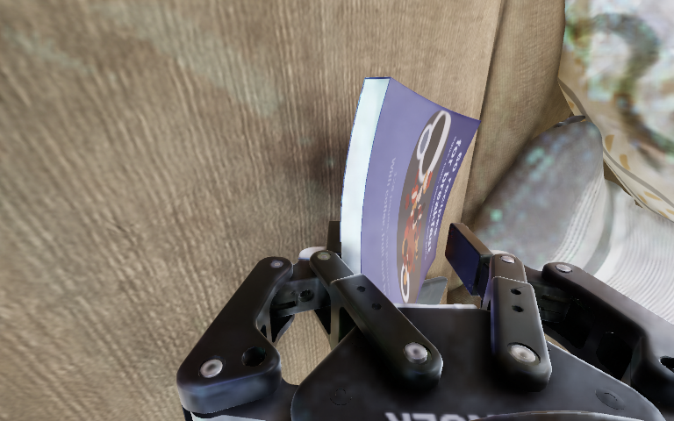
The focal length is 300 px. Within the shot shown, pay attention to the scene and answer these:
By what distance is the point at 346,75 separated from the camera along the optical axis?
0.174 meters

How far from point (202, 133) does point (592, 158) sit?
48.3cm

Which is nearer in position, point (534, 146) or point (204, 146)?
point (204, 146)

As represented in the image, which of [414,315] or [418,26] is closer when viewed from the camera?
[414,315]

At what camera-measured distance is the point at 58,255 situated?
11.4 cm

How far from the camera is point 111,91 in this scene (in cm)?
10.5

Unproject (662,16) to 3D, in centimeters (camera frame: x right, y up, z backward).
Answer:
(35.2, 21.0, -31.9)

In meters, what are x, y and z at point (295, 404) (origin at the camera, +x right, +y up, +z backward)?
(-0.009, -0.044, -0.067)

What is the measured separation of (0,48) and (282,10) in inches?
3.87

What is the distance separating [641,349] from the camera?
0.079m

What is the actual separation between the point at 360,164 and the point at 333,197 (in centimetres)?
7.7

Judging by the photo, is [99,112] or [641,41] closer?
[99,112]

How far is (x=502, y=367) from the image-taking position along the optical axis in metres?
0.069

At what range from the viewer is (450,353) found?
7.8cm

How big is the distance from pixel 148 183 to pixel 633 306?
18.1 centimetres

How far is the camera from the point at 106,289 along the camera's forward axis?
0.426ft

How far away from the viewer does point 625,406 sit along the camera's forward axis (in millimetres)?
65
